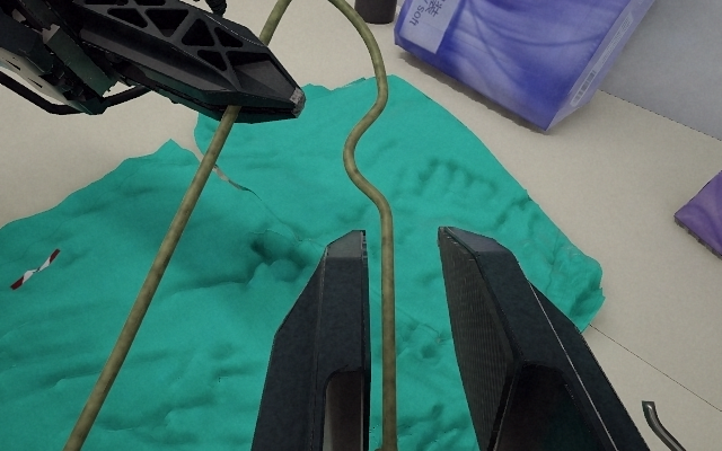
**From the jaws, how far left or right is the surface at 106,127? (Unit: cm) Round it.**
25 cm to the left

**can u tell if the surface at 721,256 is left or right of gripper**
right

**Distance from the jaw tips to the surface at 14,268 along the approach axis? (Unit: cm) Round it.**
13 cm

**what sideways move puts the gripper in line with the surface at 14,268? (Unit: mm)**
238 mm to the left

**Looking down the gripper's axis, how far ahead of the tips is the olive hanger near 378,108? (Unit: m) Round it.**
0.05 m

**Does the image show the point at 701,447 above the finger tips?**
no

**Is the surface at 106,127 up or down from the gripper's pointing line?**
down

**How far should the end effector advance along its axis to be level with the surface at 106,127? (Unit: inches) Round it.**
11 in

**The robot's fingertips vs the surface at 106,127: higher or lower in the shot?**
lower

